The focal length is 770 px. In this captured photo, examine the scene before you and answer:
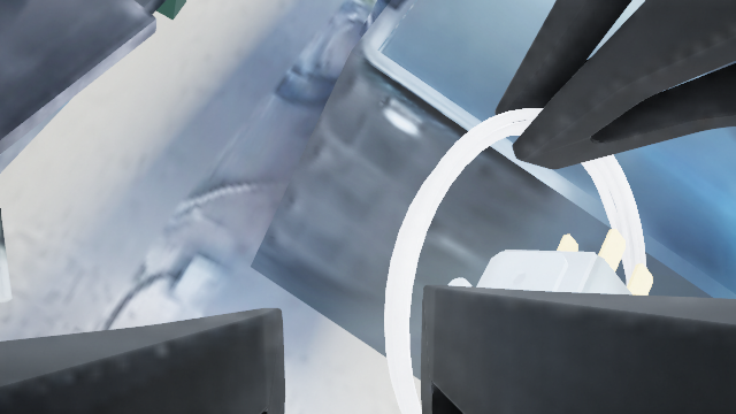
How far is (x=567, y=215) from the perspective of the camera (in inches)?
25.15

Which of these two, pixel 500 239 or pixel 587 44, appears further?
pixel 500 239

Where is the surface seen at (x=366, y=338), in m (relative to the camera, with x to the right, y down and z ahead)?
(-0.002, 0.187, 1.090)

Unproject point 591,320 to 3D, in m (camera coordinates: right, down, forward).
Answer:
(0.009, 0.005, 0.031)

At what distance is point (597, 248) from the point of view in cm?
65.4

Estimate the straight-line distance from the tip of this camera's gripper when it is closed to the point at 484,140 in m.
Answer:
0.07

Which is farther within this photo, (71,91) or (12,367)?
(71,91)

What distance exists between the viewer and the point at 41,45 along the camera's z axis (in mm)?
297

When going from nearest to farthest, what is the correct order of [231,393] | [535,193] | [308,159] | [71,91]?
[231,393], [71,91], [535,193], [308,159]

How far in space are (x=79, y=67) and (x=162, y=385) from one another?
279 millimetres

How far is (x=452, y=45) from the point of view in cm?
66.4

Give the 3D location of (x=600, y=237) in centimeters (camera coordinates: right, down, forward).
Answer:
(19.4, 2.5, 63.9)

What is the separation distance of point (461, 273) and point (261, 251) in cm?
33.3

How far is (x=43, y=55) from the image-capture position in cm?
29.5

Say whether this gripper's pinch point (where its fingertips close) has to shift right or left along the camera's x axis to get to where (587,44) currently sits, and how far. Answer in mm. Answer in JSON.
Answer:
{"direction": "right", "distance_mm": 43}

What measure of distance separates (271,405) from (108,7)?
0.27 metres

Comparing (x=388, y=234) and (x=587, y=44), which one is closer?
(x=587, y=44)

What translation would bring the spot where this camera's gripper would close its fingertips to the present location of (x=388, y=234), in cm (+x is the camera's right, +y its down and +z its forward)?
(2.3, 1.1, 72.3)

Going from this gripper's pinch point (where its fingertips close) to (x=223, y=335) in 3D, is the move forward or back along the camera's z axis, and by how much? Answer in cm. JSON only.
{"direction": "back", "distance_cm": 3.5}

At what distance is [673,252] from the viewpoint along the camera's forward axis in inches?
24.91

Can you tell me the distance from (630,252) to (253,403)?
135 mm

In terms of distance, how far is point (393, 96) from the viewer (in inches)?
24.86

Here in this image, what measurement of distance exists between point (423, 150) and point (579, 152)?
1.674 ft

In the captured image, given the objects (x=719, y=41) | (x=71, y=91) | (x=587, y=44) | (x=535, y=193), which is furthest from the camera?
(x=535, y=193)

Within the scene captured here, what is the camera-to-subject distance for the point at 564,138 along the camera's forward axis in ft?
0.50

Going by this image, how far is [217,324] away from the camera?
2.41 inches

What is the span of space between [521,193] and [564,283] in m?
0.50
